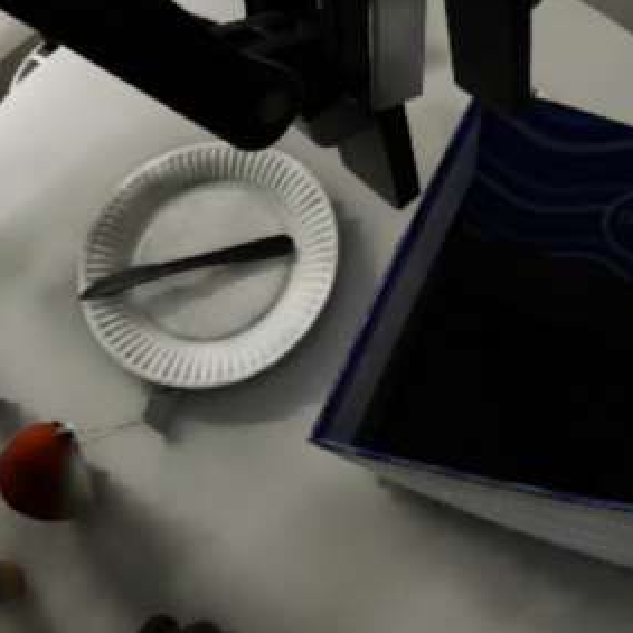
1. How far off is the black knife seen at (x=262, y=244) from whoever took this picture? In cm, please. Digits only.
44.9
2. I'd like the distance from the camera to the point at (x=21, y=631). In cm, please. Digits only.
36.5
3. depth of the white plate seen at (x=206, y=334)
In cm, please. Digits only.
43.2
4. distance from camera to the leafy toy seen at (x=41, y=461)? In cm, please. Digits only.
34.1
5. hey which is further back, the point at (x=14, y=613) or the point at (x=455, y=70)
point at (x=14, y=613)
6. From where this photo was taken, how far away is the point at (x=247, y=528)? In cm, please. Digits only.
38.3
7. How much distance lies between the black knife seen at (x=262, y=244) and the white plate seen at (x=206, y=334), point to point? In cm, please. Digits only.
8.6
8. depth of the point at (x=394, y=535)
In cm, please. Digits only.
37.1
